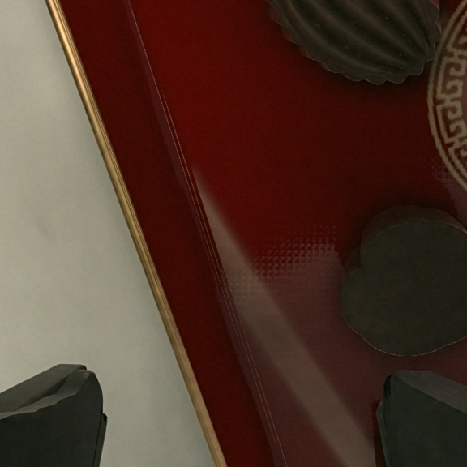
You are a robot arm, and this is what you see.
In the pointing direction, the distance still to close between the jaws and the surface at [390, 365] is 2.3 centimeters.
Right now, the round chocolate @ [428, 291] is 3.9 centimeters from the gripper tips.
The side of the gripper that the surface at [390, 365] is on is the right.
